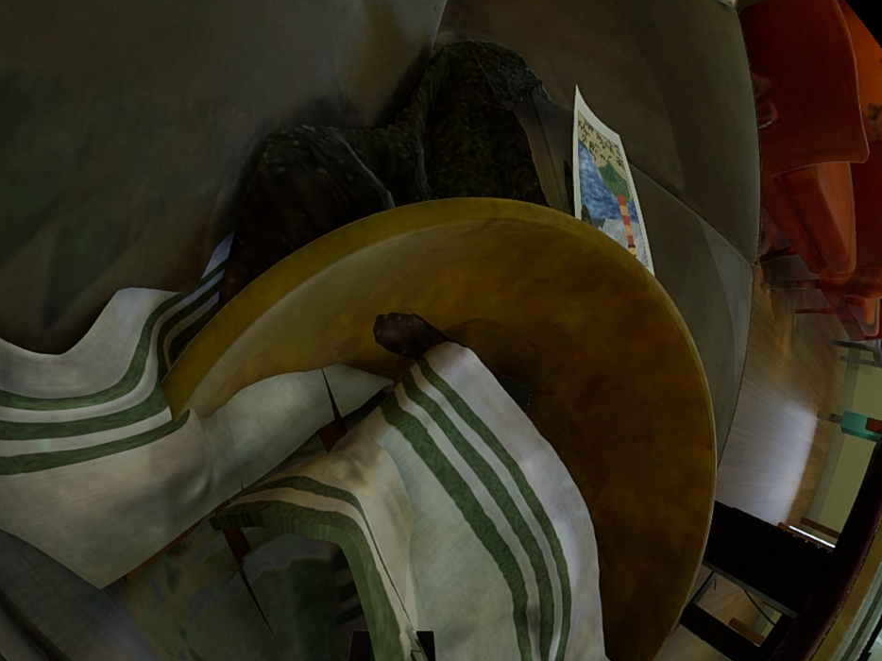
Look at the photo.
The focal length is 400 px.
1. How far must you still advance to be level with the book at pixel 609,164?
roughly 190 mm
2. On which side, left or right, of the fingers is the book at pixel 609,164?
right
